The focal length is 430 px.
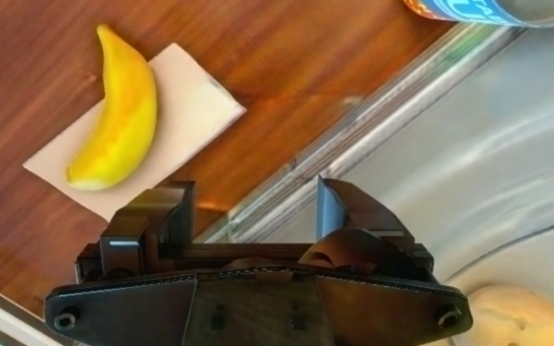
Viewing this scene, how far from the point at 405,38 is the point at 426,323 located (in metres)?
0.194

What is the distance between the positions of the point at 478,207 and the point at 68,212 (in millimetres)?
229

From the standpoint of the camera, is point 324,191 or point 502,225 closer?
point 324,191

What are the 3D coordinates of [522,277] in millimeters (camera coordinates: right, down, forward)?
(112, 48, 203)

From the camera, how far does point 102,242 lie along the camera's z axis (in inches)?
4.26

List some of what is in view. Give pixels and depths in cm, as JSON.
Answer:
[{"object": "yellow banana", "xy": [124, 105], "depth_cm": 21.1}]

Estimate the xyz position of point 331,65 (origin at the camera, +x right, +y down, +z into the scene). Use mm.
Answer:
(31, -63, 254)

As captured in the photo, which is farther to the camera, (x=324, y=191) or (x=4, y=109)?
(x=4, y=109)

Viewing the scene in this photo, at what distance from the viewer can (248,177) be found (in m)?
0.274

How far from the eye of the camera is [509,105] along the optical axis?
19.1cm

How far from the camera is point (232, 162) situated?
10.54 inches

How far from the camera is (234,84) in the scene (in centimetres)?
24.8

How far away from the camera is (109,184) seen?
23.3 cm

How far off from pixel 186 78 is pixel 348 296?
0.173 metres

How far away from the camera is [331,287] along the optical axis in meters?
0.100

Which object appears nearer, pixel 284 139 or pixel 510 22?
pixel 510 22

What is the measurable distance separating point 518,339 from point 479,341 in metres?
0.015

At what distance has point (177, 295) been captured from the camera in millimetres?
99
